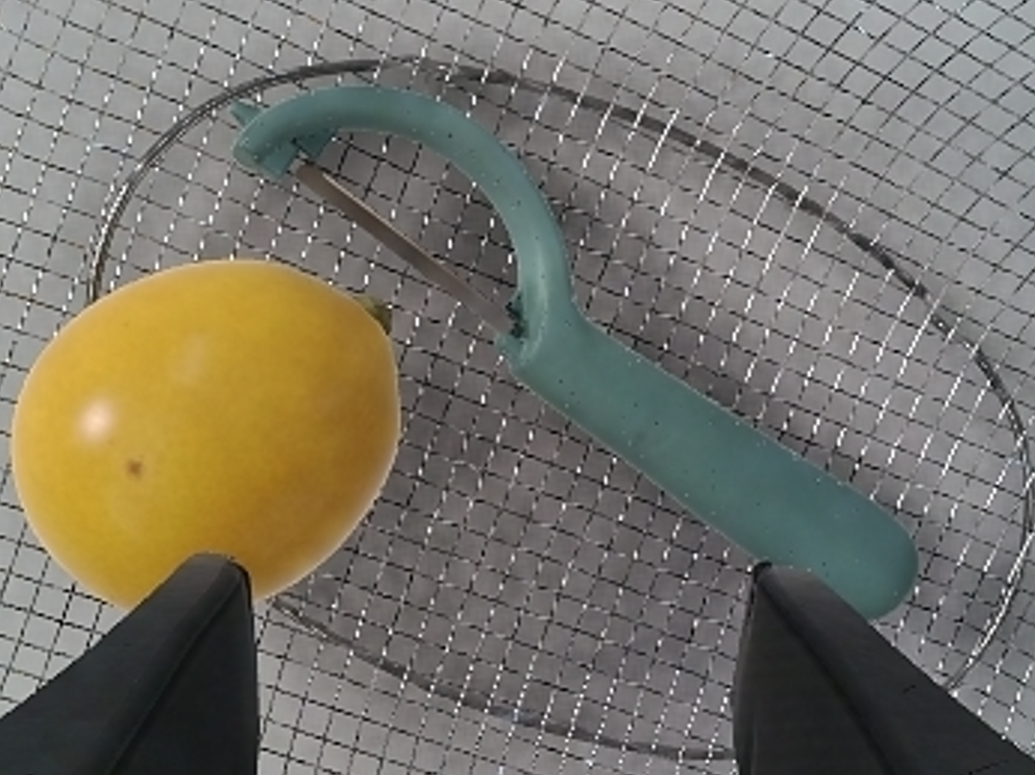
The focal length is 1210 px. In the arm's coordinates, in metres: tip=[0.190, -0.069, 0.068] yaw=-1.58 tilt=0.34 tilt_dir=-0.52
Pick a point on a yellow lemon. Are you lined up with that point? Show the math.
Yellow lemon: at (216, 390)
Spot straight below the gripper: (385, 433)
Gap right in the picture ≈ -0.031 m
Gap up in the picture ≈ 0.018 m
Picture right, in the arm's axes = (cos(yaw), sin(yaw)) = (cos(-1.58), sin(-1.58)) = (-0.009, -1.000)
Picture up, in the arm's axes = (-sin(yaw), cos(yaw)) = (1.000, -0.009)
Move = gap right × picture right + gap up × picture up = -0.031 × (-0.009, -1.000) + 0.018 × (1.000, -0.009) = (0.018, 0.031) m
Goal = tip + move = (0.190, -0.069) + (0.018, 0.031) = (0.208, -0.038) m
Length of the move = √(0.018² + 0.031²) = 0.036 m
Lined up (within 0.02 m)? 0.036 ≥ 0.02, so no
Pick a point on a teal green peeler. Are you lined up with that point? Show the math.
Teal green peeler: at (620, 393)
Spot straight below the gripper: (385, 433)
Gap right in the picture ≈ 0.042 m
Gap up in the picture ≈ 0.012 m
Picture right, in the arm's axes = (cos(yaw), sin(yaw)) = (cos(-1.58), sin(-1.58)) = (-0.009, -1.000)
Picture up, in the arm's axes = (-sin(yaw), cos(yaw)) = (1.000, -0.009)
Move = gap right × picture right + gap up × picture up = 0.042 × (-0.009, -1.000) + 0.012 × (1.000, -0.009) = (0.012, -0.042) m
Goal = tip + move = (0.190, -0.069) + (0.012, -0.042) = (0.202, -0.111) m
Length of the move = √(0.012² + (-0.042)²) = 0.044 m
Lined up (within 0.02 m)? 0.044 ≥ 0.02, so no
